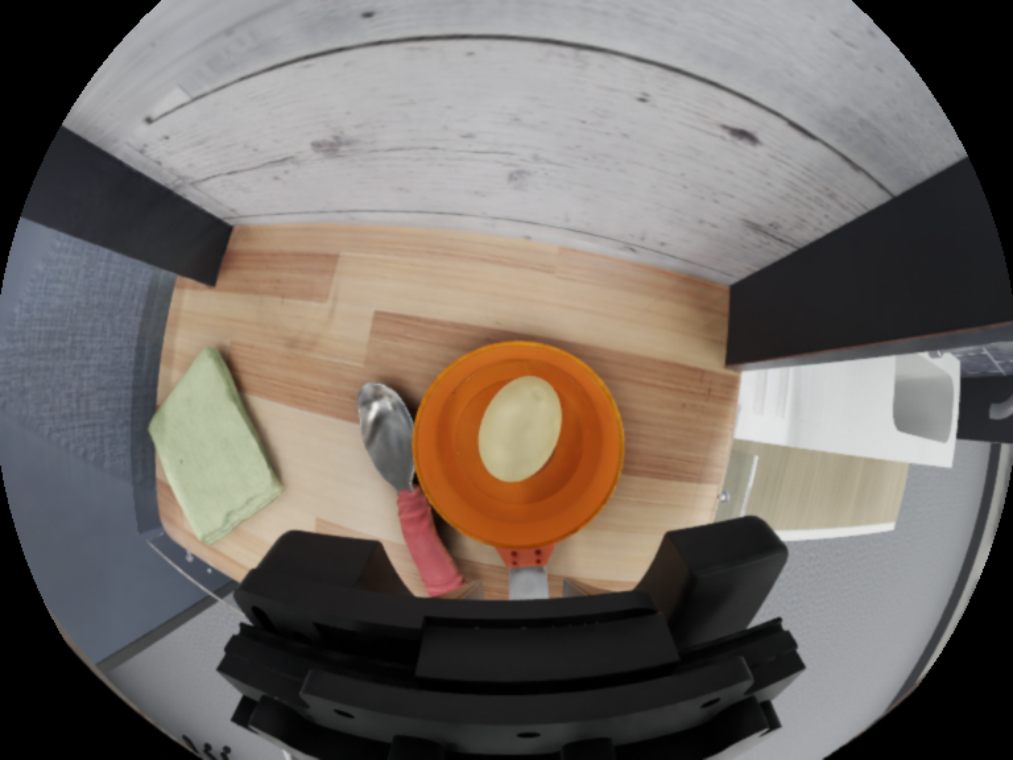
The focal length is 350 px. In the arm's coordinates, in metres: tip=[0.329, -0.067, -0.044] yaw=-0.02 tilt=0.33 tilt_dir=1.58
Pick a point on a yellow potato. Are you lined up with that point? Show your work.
Yellow potato: pixel (519, 421)
Going straight down, the gripper lands at: (523, 581)
Error right in the picture ≈ -0.001 m
Error up in the picture ≈ 0.077 m
Picture right, in the arm's axes = (cos(yaw), sin(yaw)) = (cos(-0.02), sin(-0.02)) = (1.000, -0.020)
Picture up, in the arm's axes = (-sin(yaw), cos(yaw)) = (0.020, 1.000)
Move = error right × picture right + error up × picture up = -0.001 × (1.000, -0.020) + 0.077 × (0.020, 1.000) = (0.001, 0.077) m
New position = tip + move = (0.329, -0.067) + (0.001, 0.077) = (0.330, 0.010) m
Distance to move = √(0.001² + 0.077²) = 0.077 m
Lined up (within 0.02 m)? 0.077 ≥ 0.02, so no
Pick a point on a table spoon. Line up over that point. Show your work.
Table spoon: pixel (387, 447)
Going straight down, the gripper lands at: (523, 581)
Error right in the picture ≈ -0.066 m
Error up in the picture ≈ 0.062 m
Picture right, in the arm's axes = (cos(yaw), sin(yaw)) = (cos(-0.02), sin(-0.02)) = (1.000, -0.020)
Picture up, in the arm's axes = (-sin(yaw), cos(yaw)) = (0.020, 1.000)
Move = error right × picture right + error up × picture up = -0.066 × (1.000, -0.020) + 0.062 × (0.020, 1.000) = (-0.065, 0.063) m
New position = tip + move = (0.329, -0.067) + (-0.065, 0.063) = (0.264, -0.004) m
Distance to move = √((-0.065)² + 0.063²) = 0.091 m
Lined up before moving (within 0.02 m)? 0.091 ≥ 0.02, so no
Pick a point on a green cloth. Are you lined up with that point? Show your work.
Green cloth: pixel (207, 400)
Going straight down, the gripper lands at: (523, 581)
Error right in the picture ≈ -0.195 m
Error up in the picture ≈ 0.086 m
Picture right, in the arm's axes = (cos(yaw), sin(yaw)) = (cos(-0.02), sin(-0.02)) = (1.000, -0.020)
Picture up, in the arm's axes = (-sin(yaw), cos(yaw)) = (0.020, 1.000)
Move = error right × picture right + error up × picture up = -0.195 × (1.000, -0.020) + 0.086 × (0.020, 1.000) = (-0.193, 0.090) m
New position = tip + move = (0.329, -0.067) + (-0.193, 0.090) = (0.136, 0.023) m
Distance to move = √((-0.193)² + 0.090²) = 0.213 m
Lined up (within 0.02 m)? 0.213 ≥ 0.02, so no
